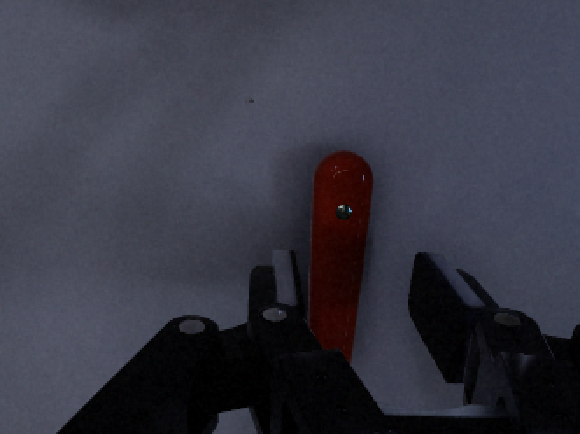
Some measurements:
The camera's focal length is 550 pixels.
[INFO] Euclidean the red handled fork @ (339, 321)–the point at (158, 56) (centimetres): 9.7
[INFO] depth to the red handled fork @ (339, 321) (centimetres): 17.6
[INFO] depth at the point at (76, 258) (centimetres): 17.7
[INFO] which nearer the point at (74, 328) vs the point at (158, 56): point at (158, 56)
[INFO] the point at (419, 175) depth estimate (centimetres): 17.7
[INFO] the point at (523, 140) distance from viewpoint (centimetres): 17.6
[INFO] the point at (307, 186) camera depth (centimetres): 17.5
